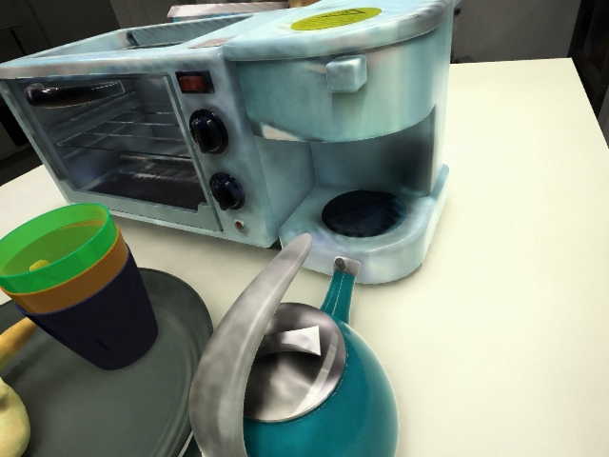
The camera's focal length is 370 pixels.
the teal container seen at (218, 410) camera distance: 14cm
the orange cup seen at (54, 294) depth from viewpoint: 22cm
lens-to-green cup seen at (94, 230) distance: 28cm
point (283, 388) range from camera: 18cm
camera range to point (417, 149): 33cm
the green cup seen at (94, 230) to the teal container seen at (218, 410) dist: 20cm
